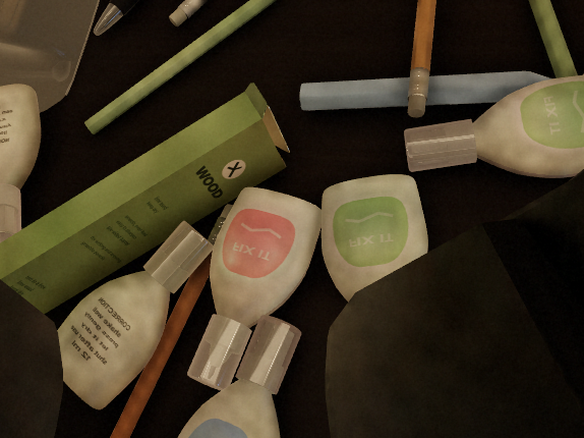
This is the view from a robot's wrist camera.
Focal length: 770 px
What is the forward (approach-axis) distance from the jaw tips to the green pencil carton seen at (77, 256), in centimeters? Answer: 18.1cm
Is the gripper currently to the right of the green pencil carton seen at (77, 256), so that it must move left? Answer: yes
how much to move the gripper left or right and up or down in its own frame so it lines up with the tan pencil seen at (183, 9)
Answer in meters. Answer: left: 0.010m, down: 0.032m
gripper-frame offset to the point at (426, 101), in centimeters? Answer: right: 8.8cm, down: 4.9cm, forward: 21.0cm
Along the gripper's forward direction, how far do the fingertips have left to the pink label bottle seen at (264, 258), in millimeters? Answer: 164mm
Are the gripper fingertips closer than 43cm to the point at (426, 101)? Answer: yes
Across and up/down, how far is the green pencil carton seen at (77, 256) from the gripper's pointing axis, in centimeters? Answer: left: 5.0cm, down: 10.3cm
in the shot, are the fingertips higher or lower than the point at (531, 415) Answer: higher
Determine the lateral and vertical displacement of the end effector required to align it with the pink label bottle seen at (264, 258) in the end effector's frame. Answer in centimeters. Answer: right: 2.2cm, down: 9.3cm
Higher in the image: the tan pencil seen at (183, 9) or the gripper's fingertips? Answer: the tan pencil seen at (183, 9)
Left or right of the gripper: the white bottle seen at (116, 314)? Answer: left
